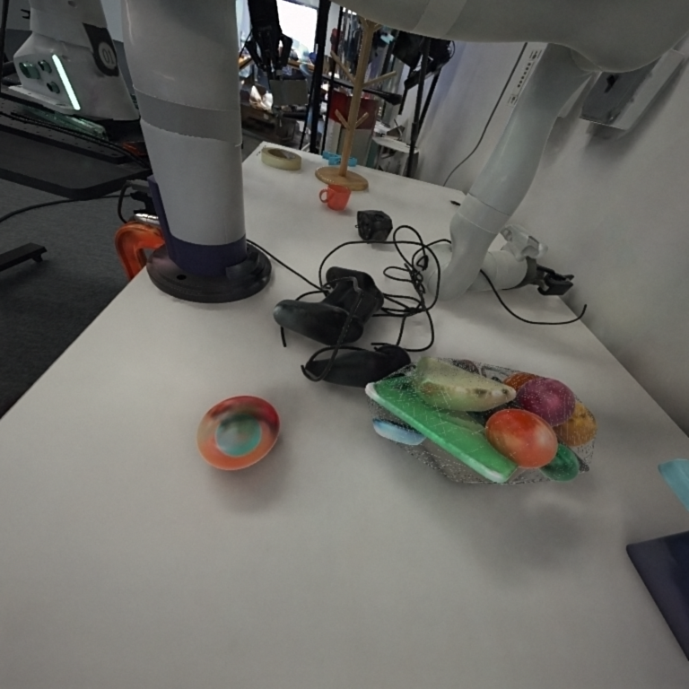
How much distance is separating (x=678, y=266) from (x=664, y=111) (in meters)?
0.283

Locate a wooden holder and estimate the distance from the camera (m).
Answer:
[324,175], 0.783 m

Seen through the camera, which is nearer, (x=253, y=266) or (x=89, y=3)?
(x=253, y=266)

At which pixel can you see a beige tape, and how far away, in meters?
(273, 157), 0.757 meters

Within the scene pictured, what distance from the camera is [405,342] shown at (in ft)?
1.251

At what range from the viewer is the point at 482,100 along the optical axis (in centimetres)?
101.7

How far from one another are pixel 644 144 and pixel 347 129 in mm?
622

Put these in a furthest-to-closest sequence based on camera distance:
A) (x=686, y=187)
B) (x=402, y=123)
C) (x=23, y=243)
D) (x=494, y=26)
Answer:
(x=402, y=123) > (x=23, y=243) > (x=686, y=187) > (x=494, y=26)

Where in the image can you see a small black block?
[379,222]

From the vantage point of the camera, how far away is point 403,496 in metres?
0.240

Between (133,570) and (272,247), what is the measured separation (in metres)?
0.439

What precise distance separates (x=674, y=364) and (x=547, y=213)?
0.439 metres

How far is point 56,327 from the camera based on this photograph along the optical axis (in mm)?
1106

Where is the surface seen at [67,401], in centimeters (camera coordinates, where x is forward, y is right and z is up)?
(23.4, -23.9, -4.9)

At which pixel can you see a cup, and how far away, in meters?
(338, 196), 0.628 meters

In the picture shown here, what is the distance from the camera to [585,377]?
0.416 metres

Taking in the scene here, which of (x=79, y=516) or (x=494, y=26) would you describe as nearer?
(x=79, y=516)

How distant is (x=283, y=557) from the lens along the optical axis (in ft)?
0.636

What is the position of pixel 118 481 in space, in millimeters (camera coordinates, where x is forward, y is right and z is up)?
(204, -169, -103)

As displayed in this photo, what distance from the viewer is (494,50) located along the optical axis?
97.7 centimetres

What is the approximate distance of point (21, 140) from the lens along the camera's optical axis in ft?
1.682
